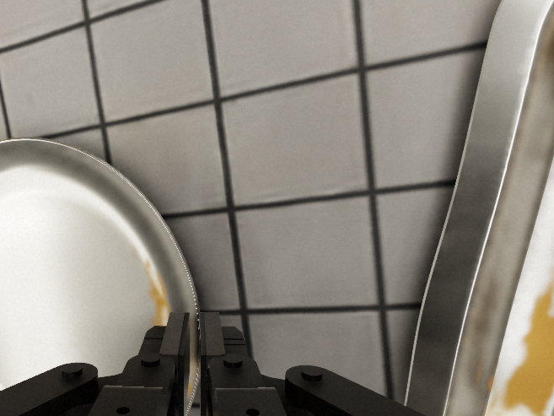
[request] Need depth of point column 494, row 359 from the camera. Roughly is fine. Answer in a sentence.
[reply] The depth of point column 494, row 359 is 15 cm.
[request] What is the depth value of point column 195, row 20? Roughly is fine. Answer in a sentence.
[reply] Point column 195, row 20 has a depth from the camera of 16 cm.
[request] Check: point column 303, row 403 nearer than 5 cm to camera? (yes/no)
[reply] no
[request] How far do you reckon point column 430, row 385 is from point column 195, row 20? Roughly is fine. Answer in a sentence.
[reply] In the real scene, point column 430, row 385 and point column 195, row 20 are separated by 14 cm, point to point.
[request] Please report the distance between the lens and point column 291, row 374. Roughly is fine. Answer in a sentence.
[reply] The camera is separated from point column 291, row 374 by 11 cm.
